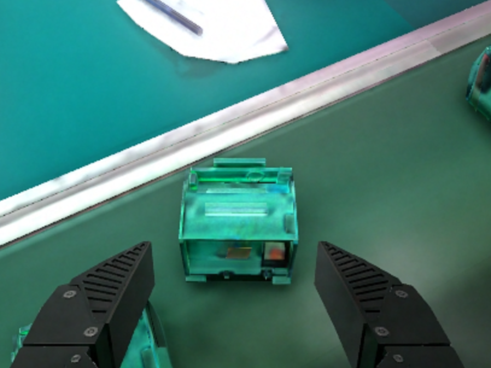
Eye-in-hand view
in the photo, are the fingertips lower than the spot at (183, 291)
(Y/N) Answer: N
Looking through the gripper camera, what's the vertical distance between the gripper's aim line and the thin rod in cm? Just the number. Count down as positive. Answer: -15.7
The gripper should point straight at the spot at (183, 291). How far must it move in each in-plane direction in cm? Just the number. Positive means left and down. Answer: (3.5, 4.4)
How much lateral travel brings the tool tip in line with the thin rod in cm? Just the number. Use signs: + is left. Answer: 5.5
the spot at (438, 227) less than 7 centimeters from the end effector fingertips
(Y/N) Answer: N
